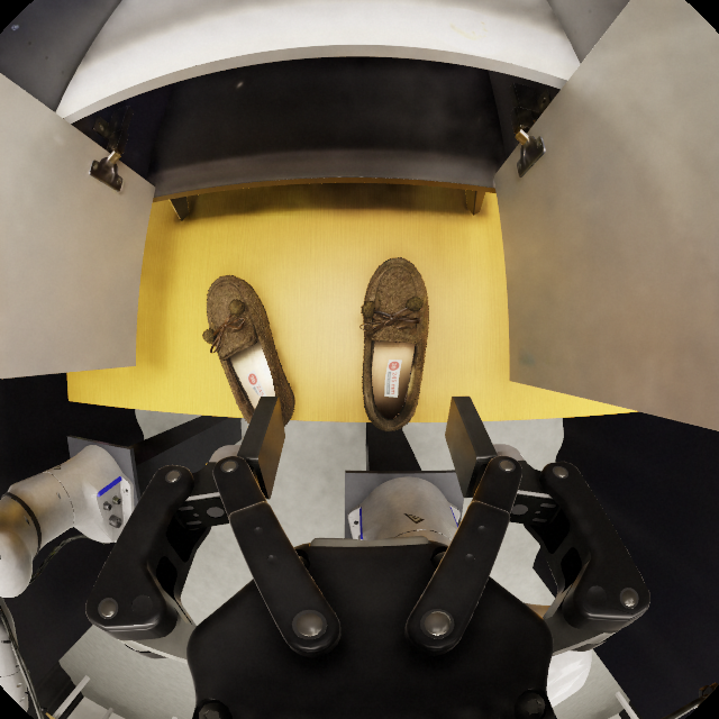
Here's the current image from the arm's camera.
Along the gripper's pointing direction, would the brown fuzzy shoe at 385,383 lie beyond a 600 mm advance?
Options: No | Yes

No

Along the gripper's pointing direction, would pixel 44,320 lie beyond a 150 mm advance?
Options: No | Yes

No

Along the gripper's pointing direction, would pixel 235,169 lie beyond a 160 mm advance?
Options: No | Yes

Yes

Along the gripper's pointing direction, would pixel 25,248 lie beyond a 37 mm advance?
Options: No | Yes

Yes

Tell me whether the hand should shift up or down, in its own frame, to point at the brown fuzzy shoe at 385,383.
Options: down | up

down

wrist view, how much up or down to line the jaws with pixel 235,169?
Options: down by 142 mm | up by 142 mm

up by 142 mm

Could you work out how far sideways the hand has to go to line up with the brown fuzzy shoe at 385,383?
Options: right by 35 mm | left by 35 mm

right by 35 mm

